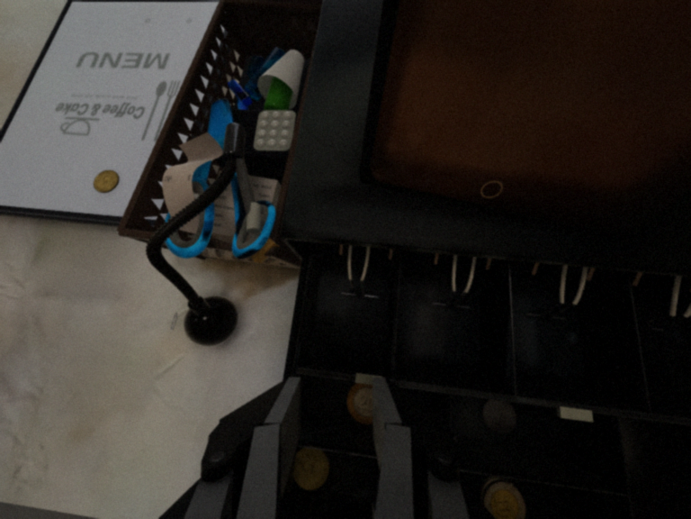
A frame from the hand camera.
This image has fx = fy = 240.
At what distance from the camera does point (347, 377) appear?
0.147 meters

At what distance from the camera does the grey coin near (496, 416) appear?
0.170 meters

At what distance from the camera does the black gooseneck stand near (216, 321) appear?
0.204 meters

At what distance from the camera does the curled receipt near (183, 194) appear?
0.170 meters

